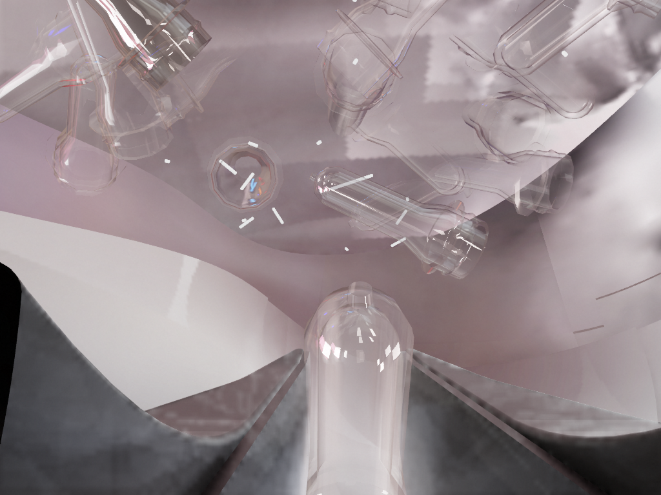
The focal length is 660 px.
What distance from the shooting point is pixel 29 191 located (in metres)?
0.28

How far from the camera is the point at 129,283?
211 mm

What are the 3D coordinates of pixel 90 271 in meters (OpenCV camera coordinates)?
(-0.074, 0.007, 0.205)

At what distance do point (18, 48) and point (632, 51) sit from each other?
0.702 feet

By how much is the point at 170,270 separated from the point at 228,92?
75 millimetres

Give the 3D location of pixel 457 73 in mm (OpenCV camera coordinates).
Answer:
(48, -66, 251)

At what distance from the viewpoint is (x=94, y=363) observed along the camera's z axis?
0.547 feet

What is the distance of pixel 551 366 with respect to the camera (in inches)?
11.37

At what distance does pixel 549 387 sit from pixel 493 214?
6.72 inches

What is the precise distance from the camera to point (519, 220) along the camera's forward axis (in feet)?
1.37

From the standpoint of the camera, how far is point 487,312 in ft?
1.19

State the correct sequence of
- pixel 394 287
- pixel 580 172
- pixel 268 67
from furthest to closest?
1. pixel 580 172
2. pixel 394 287
3. pixel 268 67

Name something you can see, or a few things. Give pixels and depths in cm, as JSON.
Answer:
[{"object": "clear preform", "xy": [146, 42], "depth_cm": 19.5}]

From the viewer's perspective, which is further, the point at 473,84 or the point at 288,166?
the point at 288,166

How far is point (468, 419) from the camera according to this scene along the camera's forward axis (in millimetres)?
63

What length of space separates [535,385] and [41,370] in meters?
0.29

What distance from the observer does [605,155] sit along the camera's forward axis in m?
0.42

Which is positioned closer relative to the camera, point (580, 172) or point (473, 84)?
point (473, 84)
